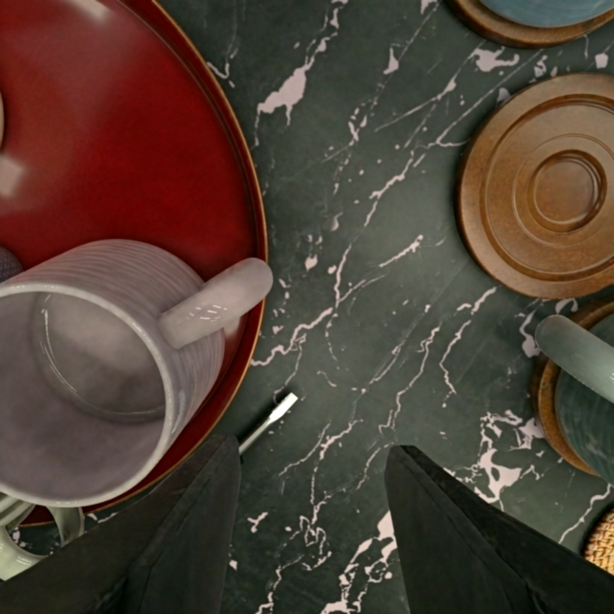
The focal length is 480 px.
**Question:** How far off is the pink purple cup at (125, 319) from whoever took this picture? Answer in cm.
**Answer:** Maybe 17.4 centimeters.

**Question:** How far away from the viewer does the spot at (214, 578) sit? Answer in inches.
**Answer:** I'd say 3.7 inches.

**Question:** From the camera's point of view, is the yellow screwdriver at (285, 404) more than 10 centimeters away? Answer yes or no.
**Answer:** yes

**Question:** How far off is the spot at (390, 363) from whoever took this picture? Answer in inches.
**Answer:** The depth is 10.8 inches.

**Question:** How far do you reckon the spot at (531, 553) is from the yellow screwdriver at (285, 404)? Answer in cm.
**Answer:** Around 21.0 centimeters, point to point.

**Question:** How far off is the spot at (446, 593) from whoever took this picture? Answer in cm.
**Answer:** The spot at (446, 593) sits about 7.7 centimeters away.

